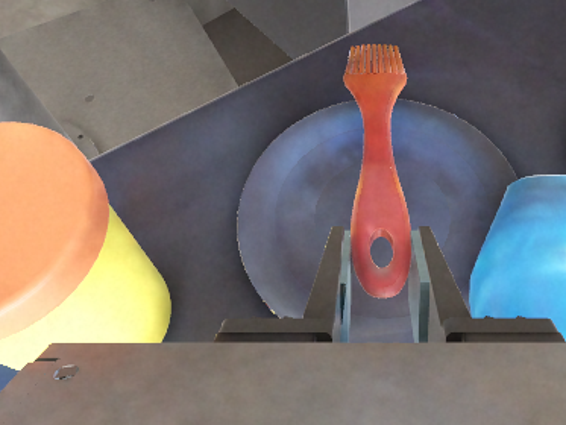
- Which is closer to where the photo was taken from, the red basting brush at pixel (381, 188) or the spot at pixel (307, 44)?
- the red basting brush at pixel (381, 188)
- does the spot at pixel (492, 201) sit further than 20 cm away from the lens
True or false?
- true
- What distance separates the red basting brush at pixel (381, 188) from the spot at pixel (199, 422)? A rough figure will do.
- 13 cm
- checking depth order, the spot at pixel (41, 260) or the spot at pixel (199, 422) nearer the camera?
- the spot at pixel (199, 422)
- What depth would a depth sensor at the camera report for the spot at pixel (273, 147)? A rough figure will do.
- 30 cm
- Find the depth of the spot at pixel (393, 333). A rough figure will do.
- 24 cm
- How far is the spot at pixel (111, 202) from where the picture was taken? A rough figure will do.
- 31 cm
- Say how far the spot at pixel (273, 147) is from the spot at pixel (41, 260). A rough figure will do.
- 15 cm
